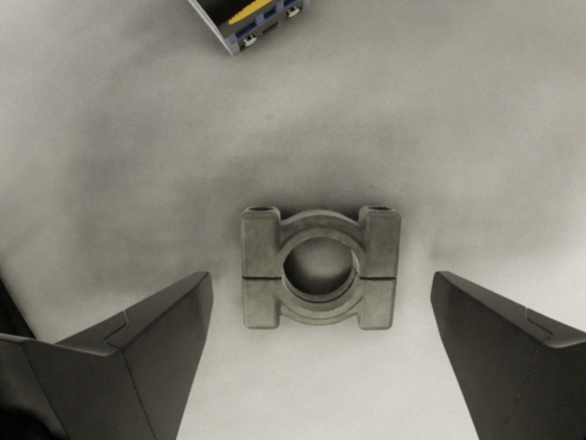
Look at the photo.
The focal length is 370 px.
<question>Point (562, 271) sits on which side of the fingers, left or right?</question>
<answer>Right</answer>
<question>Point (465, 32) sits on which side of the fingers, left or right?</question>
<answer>Right</answer>
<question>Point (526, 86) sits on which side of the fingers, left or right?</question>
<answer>Right</answer>
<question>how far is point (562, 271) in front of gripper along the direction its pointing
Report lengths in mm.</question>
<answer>About 18 mm</answer>
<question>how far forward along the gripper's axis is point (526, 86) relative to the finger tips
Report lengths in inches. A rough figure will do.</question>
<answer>About 1 in</answer>
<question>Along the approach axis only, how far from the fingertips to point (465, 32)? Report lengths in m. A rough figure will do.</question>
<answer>About 0.03 m</answer>
